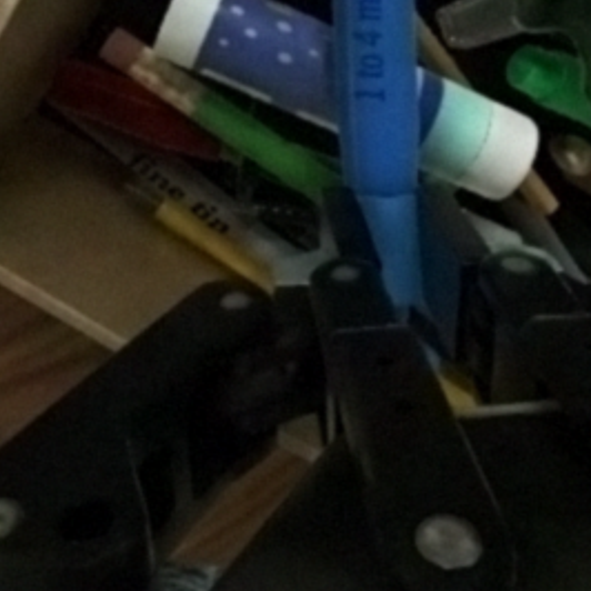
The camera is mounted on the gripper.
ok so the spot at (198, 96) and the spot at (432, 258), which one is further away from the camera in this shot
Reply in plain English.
That's the spot at (198, 96).
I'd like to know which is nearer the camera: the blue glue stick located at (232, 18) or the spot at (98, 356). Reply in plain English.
The blue glue stick located at (232, 18) is nearer.
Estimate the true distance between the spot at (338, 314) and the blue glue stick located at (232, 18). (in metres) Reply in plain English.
That's roughly 0.082 m.
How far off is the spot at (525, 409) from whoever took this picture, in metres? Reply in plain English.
The spot at (525, 409) sits about 0.103 m away.
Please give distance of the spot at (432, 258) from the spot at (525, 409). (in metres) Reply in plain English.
Looks like 0.057 m.
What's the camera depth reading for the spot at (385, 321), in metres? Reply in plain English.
0.113 m, roughly.
